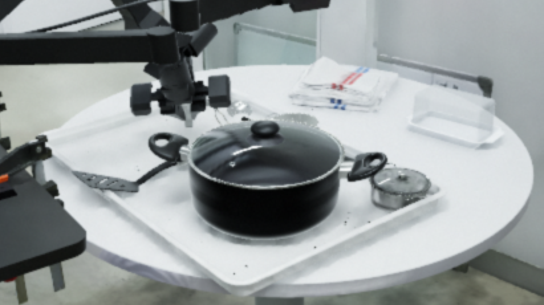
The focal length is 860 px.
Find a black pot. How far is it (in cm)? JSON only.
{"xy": [212, 204], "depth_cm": 129.7}
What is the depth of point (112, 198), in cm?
141.0
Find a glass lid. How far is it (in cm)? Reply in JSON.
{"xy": [280, 166], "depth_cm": 127.8}
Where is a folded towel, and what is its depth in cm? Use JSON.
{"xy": [344, 85], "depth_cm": 175.3}
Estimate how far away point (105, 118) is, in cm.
171.2
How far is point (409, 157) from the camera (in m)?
1.568
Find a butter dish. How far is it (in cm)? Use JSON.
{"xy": [435, 135], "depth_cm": 162.9}
